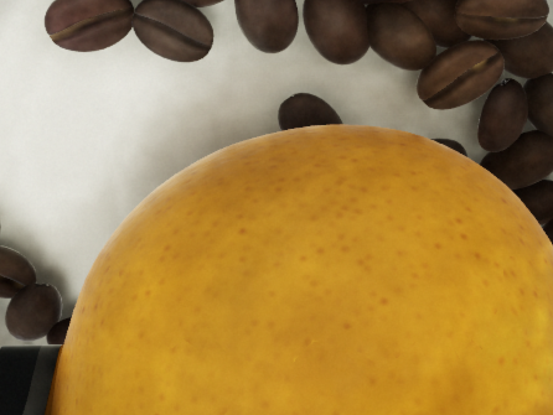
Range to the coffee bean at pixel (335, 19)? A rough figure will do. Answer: 13 cm
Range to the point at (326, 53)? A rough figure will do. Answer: 13 cm
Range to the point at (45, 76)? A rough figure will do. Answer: 14 cm
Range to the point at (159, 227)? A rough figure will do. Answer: 11 cm
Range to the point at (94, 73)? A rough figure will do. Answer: 14 cm
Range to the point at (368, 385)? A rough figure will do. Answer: 9 cm
